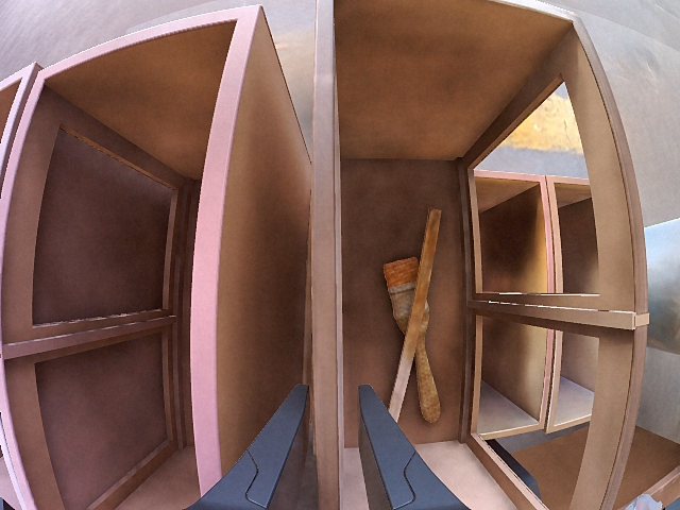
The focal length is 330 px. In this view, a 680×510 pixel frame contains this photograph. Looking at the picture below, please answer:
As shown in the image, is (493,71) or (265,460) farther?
(493,71)

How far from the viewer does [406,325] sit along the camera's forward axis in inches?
10.25

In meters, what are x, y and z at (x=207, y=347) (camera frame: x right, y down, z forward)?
(-0.037, 0.026, 0.085)

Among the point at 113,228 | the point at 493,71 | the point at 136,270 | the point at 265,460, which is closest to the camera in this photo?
the point at 265,460

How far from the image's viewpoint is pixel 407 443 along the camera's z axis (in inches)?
2.90

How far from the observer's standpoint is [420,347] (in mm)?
260

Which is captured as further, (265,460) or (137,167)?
(137,167)

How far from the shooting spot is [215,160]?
0.090 metres

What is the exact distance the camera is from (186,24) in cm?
9.7

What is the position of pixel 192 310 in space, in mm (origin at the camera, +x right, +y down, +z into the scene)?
(-42, 16, 86)

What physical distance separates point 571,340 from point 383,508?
46.2 centimetres

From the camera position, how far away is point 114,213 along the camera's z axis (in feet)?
0.644

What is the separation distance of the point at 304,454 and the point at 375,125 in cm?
20.6

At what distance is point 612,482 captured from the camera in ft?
0.252

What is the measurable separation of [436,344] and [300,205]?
0.162 m

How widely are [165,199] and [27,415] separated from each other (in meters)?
0.218

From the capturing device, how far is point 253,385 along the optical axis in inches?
4.86
